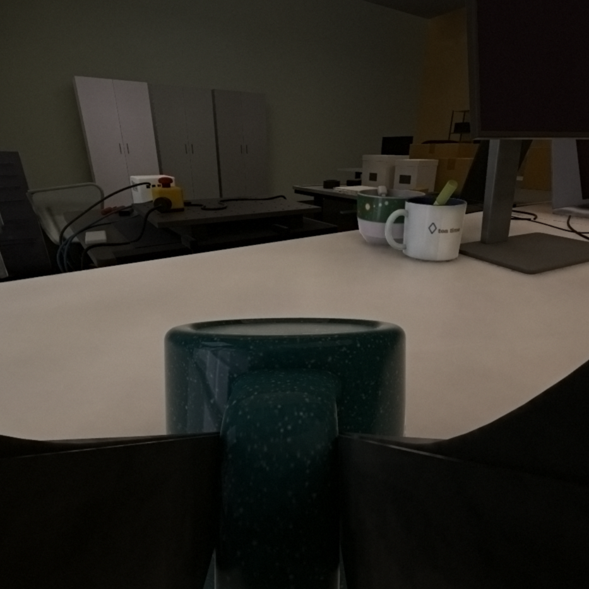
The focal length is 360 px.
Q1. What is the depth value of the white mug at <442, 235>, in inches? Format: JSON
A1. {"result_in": 22.9}

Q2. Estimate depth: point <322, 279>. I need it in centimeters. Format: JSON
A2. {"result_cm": 52.3}

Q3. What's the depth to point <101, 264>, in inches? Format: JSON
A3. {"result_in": 33.4}

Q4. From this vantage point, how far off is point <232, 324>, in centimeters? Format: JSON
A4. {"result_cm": 17.7}

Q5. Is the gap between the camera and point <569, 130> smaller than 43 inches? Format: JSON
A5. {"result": true}

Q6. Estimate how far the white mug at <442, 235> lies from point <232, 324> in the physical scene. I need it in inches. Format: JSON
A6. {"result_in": 19.6}

